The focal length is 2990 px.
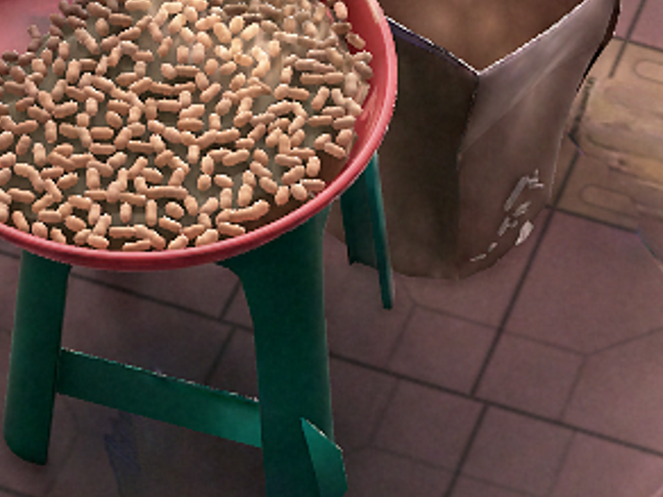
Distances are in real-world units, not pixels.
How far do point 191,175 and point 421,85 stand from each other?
0.438m

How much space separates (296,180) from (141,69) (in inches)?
8.41

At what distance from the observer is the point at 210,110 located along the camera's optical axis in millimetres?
3052

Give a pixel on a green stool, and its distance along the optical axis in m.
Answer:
[271, 284], 3.059 m

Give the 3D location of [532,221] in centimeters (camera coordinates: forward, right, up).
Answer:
(358.5, 24.1, 3.3)

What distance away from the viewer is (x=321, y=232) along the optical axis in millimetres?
3078

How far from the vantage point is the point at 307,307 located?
3102mm

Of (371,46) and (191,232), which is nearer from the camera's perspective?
(191,232)

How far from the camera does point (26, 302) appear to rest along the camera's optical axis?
3.183 meters

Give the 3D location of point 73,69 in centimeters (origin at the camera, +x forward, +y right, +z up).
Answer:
(306.4, -26.3, 18.3)

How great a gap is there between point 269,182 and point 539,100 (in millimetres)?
594

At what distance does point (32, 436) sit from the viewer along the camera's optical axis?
130.35 inches

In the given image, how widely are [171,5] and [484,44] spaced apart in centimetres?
66.7

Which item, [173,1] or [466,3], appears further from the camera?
[466,3]

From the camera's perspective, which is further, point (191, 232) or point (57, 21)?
point (57, 21)

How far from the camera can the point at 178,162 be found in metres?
2.990

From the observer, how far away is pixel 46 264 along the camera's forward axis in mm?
3121

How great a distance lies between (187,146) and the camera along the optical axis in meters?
3.018
